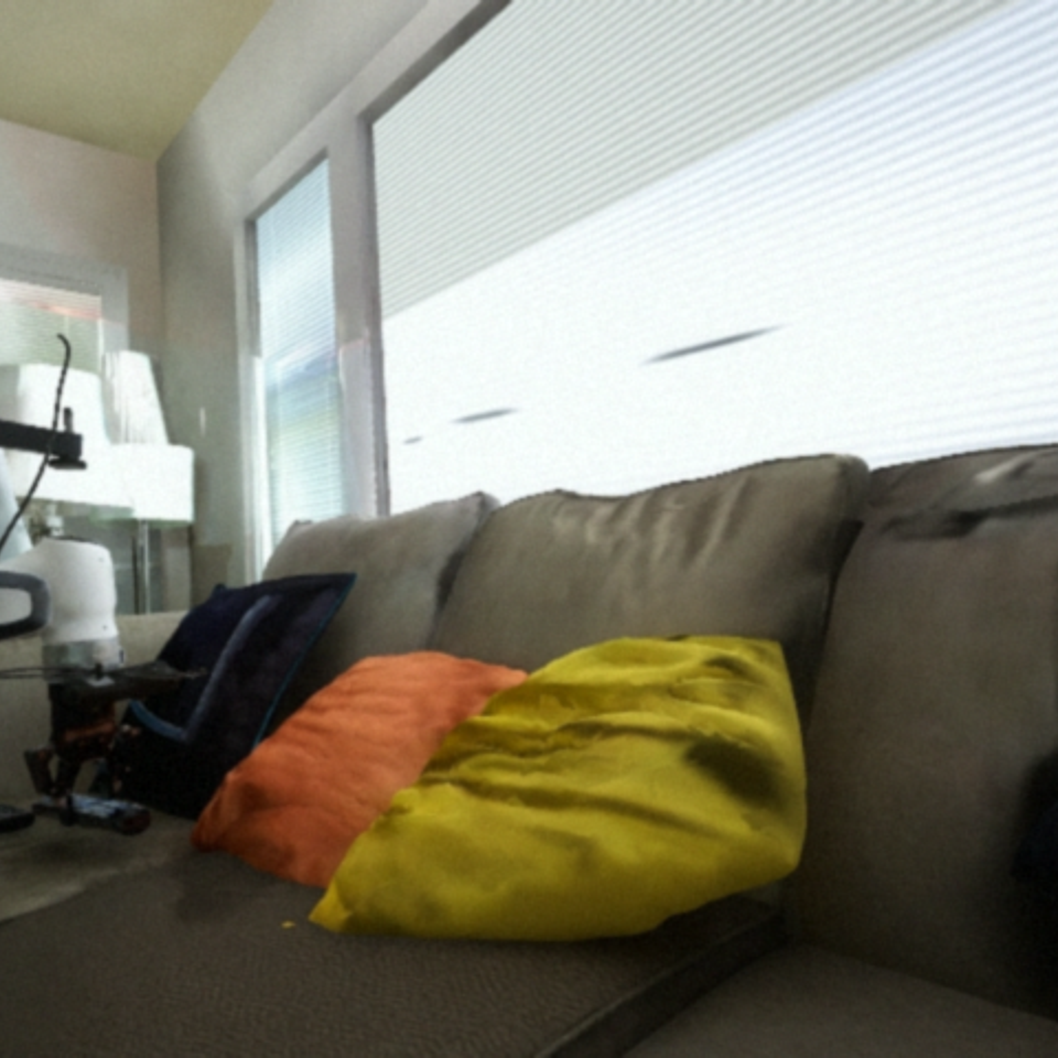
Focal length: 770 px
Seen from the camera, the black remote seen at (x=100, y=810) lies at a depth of 93 centimeters.
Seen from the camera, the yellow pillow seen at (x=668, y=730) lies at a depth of 61 centimeters.
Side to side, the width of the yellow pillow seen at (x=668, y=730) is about 35 centimeters.
